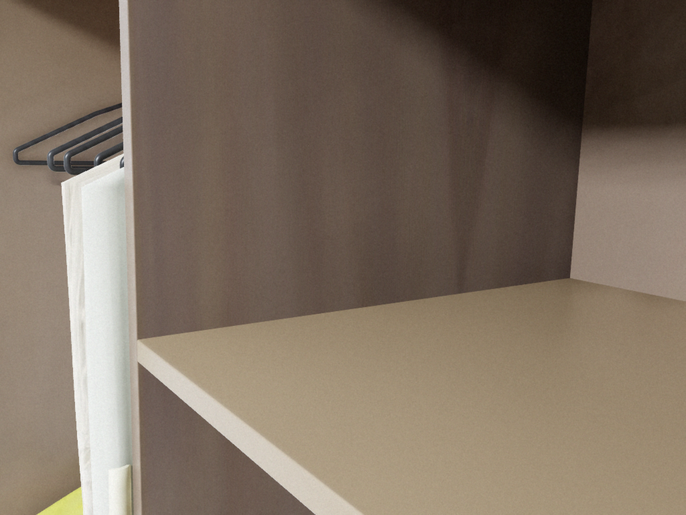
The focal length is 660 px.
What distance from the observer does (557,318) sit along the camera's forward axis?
50.2 cm

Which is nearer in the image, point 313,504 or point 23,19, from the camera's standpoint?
point 313,504

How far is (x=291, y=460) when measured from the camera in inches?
10.47

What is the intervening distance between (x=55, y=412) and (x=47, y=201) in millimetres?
288

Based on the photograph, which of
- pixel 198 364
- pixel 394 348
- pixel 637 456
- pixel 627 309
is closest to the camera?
pixel 637 456

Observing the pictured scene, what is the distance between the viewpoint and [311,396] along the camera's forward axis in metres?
0.334

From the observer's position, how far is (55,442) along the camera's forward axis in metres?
0.913

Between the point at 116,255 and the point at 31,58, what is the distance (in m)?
0.522

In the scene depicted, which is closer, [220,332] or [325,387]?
[325,387]

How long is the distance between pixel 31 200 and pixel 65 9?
0.246 meters

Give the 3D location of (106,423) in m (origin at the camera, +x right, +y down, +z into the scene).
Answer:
(-0.158, 0.110, 0.442)

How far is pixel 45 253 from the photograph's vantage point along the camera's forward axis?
870 millimetres

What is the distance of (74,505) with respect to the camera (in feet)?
2.903

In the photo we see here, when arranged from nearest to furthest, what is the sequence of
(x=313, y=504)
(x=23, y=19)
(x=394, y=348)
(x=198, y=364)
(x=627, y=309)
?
(x=313, y=504) < (x=198, y=364) < (x=394, y=348) < (x=627, y=309) < (x=23, y=19)

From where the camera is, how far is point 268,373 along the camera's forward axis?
0.367 m

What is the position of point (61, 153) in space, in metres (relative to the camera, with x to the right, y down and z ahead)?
(-0.366, -0.135, 0.863)

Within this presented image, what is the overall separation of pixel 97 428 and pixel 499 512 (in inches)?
12.00

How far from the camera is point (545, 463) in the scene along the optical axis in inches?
10.52

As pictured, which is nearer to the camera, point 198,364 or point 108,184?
point 198,364

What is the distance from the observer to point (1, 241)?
83.8cm

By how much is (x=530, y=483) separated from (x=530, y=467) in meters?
0.014

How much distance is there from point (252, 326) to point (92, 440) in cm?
13.0

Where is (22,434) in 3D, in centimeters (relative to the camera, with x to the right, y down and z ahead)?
(-42.9, 23.6, 88.7)
